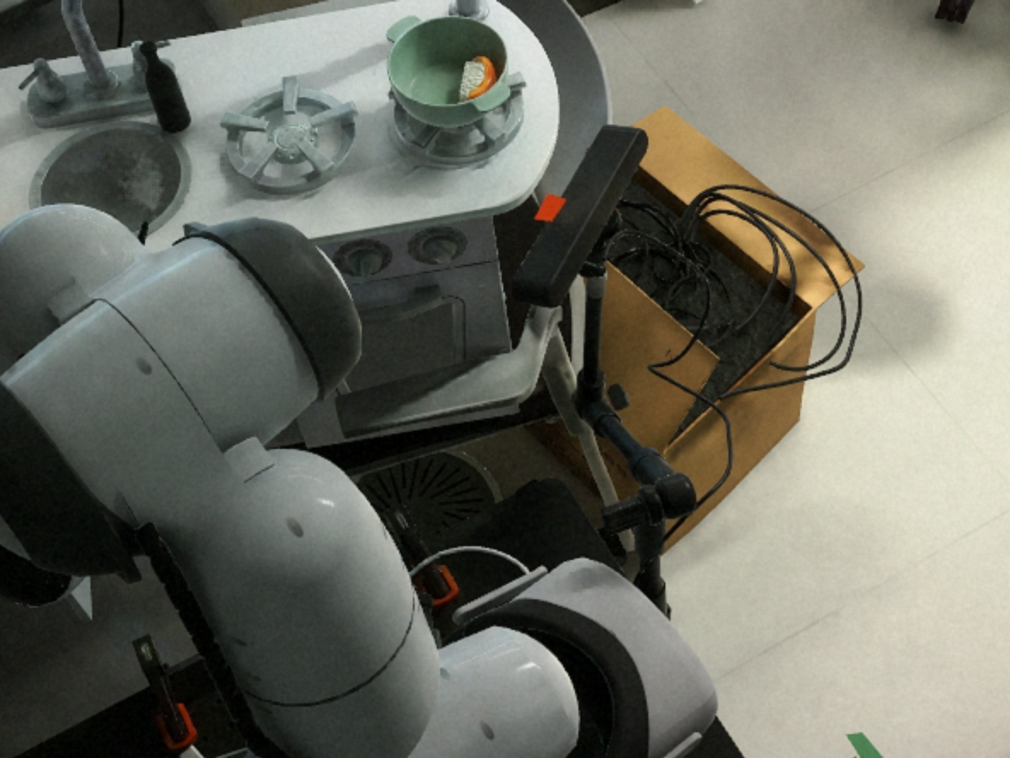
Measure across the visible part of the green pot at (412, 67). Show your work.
Actual size ≈ 11.9 cm
Opposite edges: (387, 72), (508, 67)
Apparent size = √((508 − 387)² + (72 − 67)²) = 121 px
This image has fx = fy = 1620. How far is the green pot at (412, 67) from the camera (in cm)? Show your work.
Distance from the camera = focal length × actual size ÷ apparent size = 1620 × 11.9 ÷ 121 = 159.3 cm
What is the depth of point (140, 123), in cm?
166.6
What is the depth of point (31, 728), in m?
2.268
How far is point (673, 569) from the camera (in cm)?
234.4
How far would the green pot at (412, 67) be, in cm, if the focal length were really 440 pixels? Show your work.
Distance from the camera = focal length × actual size ÷ apparent size = 440 × 11.9 ÷ 121 = 43.3 cm
